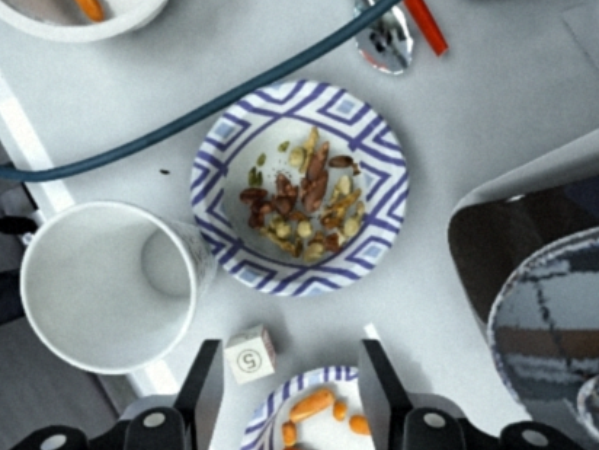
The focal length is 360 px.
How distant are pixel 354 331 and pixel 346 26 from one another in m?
0.219

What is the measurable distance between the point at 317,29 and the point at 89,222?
0.706 feet

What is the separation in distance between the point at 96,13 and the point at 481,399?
42.6 cm

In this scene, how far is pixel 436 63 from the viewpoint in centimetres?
29.3

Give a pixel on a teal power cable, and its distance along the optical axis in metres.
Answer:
(342, 35), 0.240 metres

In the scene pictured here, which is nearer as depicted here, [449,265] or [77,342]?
[77,342]

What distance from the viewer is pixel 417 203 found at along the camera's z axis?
0.967ft

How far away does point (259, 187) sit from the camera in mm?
290

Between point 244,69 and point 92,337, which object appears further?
point 244,69

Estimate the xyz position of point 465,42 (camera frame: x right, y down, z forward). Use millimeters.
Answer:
(125, -136, 293)

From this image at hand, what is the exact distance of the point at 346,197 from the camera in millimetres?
282

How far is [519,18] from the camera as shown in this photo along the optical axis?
0.294 m

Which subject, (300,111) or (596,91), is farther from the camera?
(596,91)

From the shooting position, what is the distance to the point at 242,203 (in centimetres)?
29.0

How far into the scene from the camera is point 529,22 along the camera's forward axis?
0.964ft

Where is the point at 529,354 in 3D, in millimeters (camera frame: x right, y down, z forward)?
(106, 61, 167)

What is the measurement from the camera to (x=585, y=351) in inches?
5.82

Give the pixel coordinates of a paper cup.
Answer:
(134, 280)

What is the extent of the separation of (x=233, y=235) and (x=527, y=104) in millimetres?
248

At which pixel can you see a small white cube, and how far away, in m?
(255, 347), 0.263 m

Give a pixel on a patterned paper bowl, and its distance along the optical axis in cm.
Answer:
[282,124], 28.1 cm
